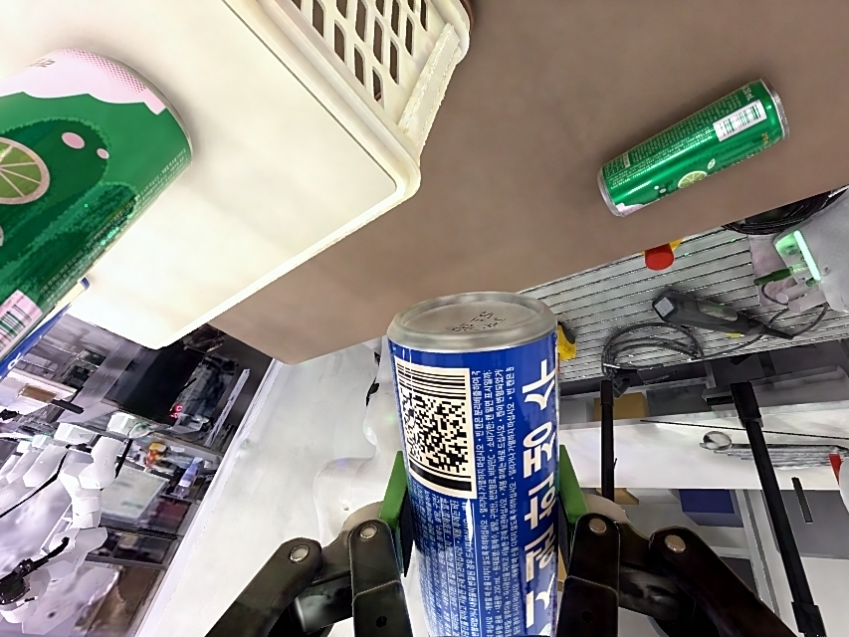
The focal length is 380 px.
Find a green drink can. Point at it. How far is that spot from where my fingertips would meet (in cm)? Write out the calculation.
Where the fingertips would meet: at (481, 465), depth ≈ 15.8 cm
Green drink can: at (664, 155), depth ≈ 31.3 cm
Forward = object depth − fingertip depth = 31.3 − 15.8 = 15.5 cm
Right of the fingertips ≈ 15.9 cm
Down from the fingertips ≈ -19.6 cm
Straight-line distance = √(forward² + right² + down²) = √(15.5² + 15.9² + (-19.6)²) = 29.6 cm
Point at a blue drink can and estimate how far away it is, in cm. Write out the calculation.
Location: (474, 509)
Edges: (405, 466), (559, 463)
Size in pixels = √((559 − 405)² + (466 − 463)²) = 154 px
Actual size ≈ 4.7 cm
Depth = focal length × actual size ÷ size in pixels = 380 × 4.7 ÷ 154 = 11.6 cm
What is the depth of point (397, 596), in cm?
8.7
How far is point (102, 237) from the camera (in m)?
0.134
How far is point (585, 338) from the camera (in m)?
0.831
